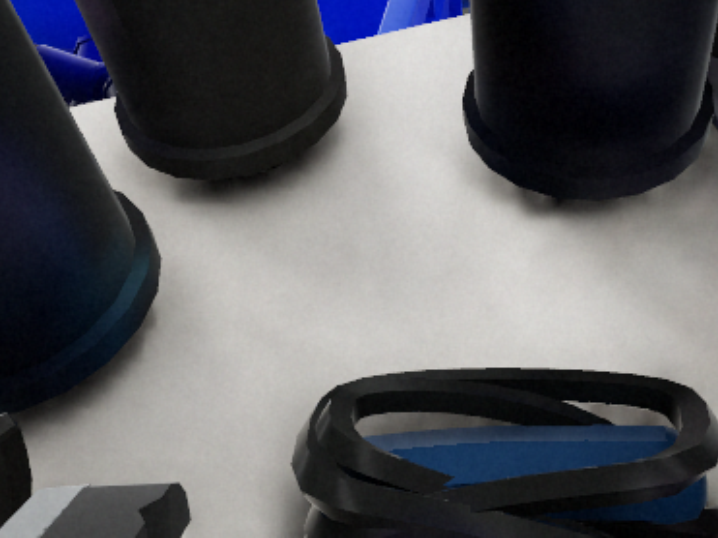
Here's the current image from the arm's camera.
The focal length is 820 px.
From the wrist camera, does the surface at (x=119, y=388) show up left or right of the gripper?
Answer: Left.
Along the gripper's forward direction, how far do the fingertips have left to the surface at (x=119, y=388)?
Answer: Approximately 0.039 m.
